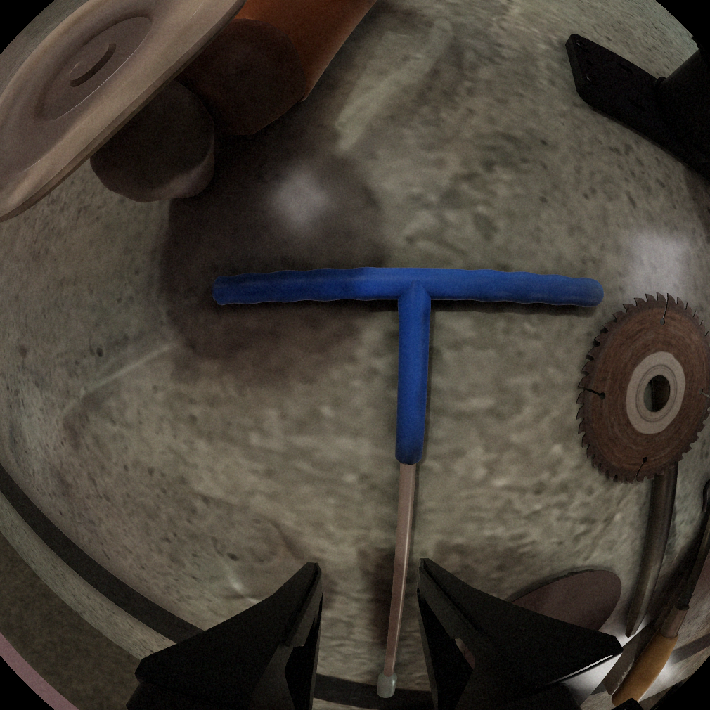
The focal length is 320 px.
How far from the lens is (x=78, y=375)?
0.16m

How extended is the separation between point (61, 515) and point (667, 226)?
1.644 ft

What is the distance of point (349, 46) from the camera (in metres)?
0.13

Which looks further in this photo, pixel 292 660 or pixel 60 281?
pixel 60 281

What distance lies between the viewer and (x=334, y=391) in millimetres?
140

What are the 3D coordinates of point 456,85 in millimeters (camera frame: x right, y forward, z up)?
(55, 123, 145)

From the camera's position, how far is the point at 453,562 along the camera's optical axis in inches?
5.54

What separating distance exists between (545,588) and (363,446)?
14.9cm

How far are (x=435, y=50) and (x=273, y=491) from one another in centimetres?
26.2

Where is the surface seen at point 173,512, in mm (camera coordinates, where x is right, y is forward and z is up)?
(-109, 155, -95)

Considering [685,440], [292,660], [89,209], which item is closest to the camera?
[292,660]

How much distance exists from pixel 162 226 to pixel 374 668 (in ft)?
1.04

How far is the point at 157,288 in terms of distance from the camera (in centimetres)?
14.6

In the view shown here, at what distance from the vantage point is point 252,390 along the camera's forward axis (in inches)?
5.67

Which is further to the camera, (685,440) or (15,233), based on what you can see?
(15,233)

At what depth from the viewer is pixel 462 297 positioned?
12.2 cm

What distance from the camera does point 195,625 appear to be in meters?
0.16
